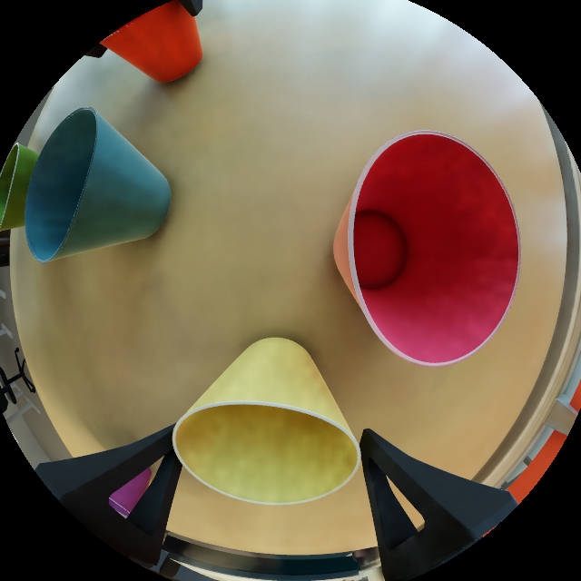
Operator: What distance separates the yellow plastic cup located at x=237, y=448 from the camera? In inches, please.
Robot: 4.0 in.
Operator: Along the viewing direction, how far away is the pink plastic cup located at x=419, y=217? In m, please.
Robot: 0.106 m.
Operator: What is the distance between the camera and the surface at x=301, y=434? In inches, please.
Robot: 4.6 in.
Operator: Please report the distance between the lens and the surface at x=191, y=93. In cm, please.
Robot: 11.3 cm.
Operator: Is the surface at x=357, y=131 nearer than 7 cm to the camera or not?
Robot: No.
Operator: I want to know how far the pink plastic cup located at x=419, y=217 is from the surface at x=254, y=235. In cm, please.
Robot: 10.3 cm.
